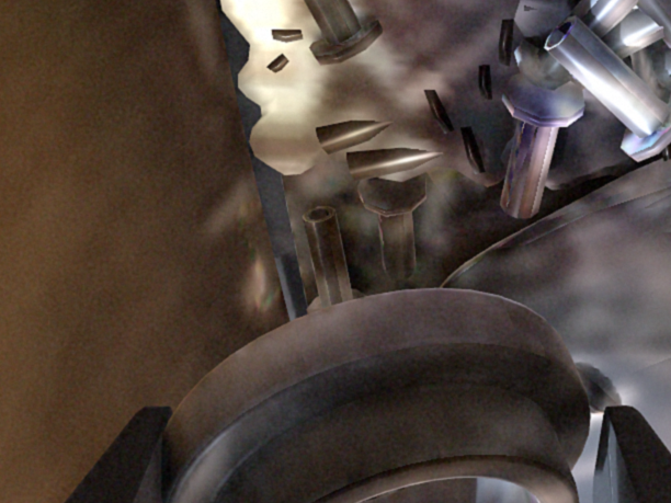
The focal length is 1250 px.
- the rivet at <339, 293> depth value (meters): 0.232
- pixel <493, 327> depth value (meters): 0.115
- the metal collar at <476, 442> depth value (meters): 0.111
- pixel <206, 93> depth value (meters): 0.211
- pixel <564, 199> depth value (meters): 0.216
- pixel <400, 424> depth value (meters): 0.111
